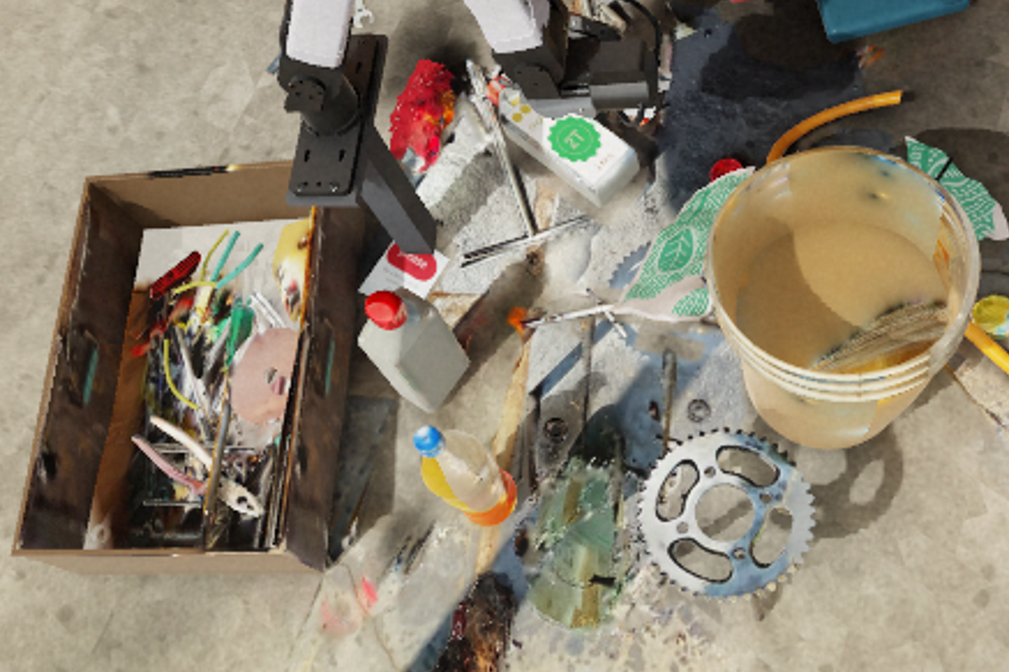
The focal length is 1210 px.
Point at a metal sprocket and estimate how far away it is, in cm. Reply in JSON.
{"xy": [749, 569], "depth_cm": 118.1}
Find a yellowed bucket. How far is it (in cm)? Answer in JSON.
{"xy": [850, 239], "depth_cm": 133.1}
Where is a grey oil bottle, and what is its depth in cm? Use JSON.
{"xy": [425, 336], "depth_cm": 137.6}
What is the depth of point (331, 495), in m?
1.49
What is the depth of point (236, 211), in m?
1.64
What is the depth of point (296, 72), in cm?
118.3
